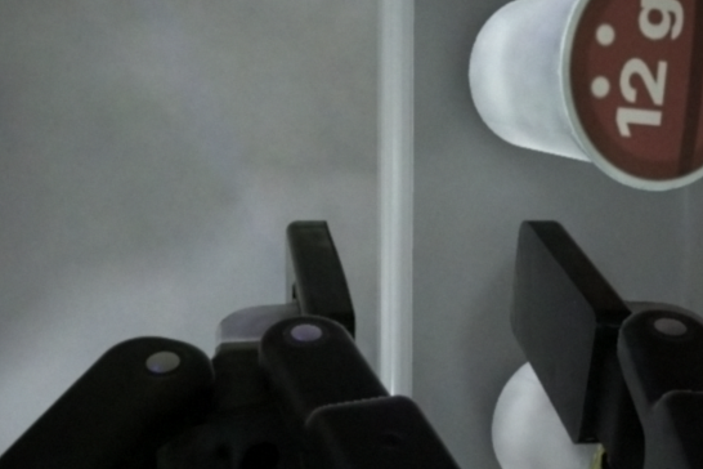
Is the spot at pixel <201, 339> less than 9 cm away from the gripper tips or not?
yes
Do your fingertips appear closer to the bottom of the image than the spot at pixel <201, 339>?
no
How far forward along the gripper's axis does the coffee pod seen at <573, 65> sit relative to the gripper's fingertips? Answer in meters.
about 0.020 m
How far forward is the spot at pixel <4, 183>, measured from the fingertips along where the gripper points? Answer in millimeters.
about 31 mm
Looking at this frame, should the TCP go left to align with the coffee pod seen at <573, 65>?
no
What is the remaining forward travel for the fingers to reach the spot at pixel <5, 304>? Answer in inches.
about 1.0 in
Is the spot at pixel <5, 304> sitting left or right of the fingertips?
left
